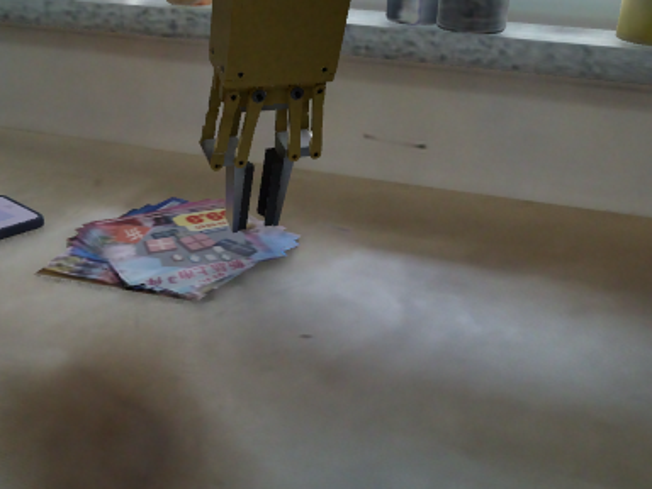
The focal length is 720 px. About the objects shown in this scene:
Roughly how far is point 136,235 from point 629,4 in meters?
0.50

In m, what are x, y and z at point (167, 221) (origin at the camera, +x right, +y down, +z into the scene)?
(-0.143, -0.021, 0.659)

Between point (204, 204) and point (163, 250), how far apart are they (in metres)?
0.11

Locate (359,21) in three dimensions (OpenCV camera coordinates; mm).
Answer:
(34, -232, 751)

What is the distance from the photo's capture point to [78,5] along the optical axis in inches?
32.25

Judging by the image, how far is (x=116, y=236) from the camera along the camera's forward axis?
628mm

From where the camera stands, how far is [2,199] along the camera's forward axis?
686mm

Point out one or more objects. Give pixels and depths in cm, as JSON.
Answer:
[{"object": "phone", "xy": [17, 214], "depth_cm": 65.5}]

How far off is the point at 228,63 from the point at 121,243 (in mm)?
210

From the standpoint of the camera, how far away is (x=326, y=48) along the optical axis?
50.1cm

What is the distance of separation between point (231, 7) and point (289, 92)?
0.08 m

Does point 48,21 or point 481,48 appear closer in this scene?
point 481,48

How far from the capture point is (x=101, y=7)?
2.661ft

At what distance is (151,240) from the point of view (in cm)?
62.2

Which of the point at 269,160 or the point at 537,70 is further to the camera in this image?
the point at 537,70

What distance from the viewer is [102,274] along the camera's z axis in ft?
1.88

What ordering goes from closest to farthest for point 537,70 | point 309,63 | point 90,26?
point 309,63 → point 537,70 → point 90,26

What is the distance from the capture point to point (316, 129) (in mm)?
556
